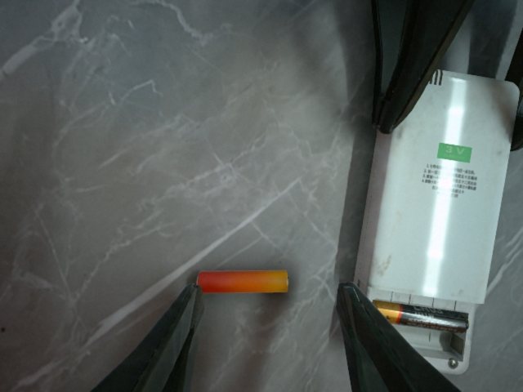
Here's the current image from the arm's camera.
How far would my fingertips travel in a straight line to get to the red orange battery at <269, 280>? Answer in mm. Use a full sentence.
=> The gap from the gripper tips to the red orange battery at <269, 280> is around 15 millimeters.
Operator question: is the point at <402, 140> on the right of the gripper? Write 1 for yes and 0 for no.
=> 1
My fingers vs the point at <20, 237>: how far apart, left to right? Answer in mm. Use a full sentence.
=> For the fingers to line up with the point at <20, 237>, the hand should shift 120 millimeters left.
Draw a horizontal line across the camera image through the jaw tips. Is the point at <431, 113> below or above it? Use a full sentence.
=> In the camera image, the point at <431, 113> is above the jaw tips.
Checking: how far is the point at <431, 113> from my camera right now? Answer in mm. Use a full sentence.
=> From the look of it, the point at <431, 113> is 105 millimeters from the camera.
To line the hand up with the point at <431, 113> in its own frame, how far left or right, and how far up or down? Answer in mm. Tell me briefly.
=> You'd move 70 millimeters right and 62 millimeters up.
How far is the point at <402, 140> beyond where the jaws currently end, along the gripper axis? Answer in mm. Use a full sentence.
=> For the fingertips to be even with the point at <402, 140>, the arm must advance 41 millimeters.
